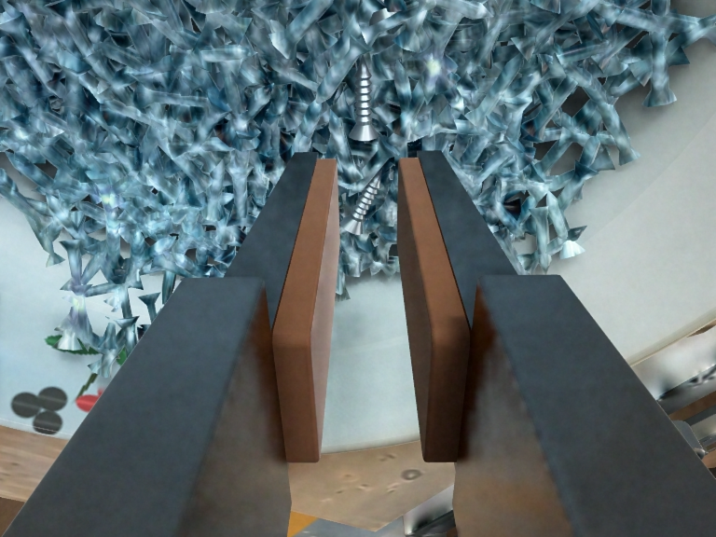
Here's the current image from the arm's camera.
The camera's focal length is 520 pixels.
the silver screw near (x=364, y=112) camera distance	0.09 metres
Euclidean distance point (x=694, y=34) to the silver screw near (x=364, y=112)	0.05 metres
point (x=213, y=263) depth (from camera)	0.12 metres
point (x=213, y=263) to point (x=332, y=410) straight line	0.04 metres
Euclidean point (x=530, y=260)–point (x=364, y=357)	0.04 metres
